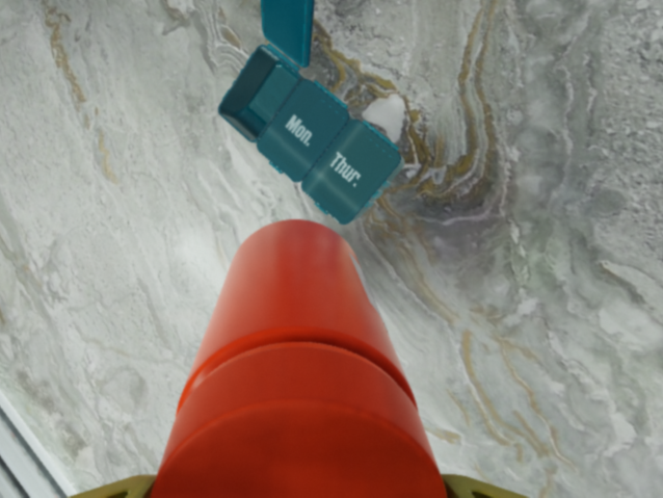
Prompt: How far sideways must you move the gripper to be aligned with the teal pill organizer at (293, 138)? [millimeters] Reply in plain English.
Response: About 2 millimeters left.

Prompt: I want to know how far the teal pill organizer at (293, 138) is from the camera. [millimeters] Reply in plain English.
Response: I'd estimate 200 millimeters.

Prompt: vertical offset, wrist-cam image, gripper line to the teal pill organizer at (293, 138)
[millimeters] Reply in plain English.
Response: Shift 60 millimeters up to line up.

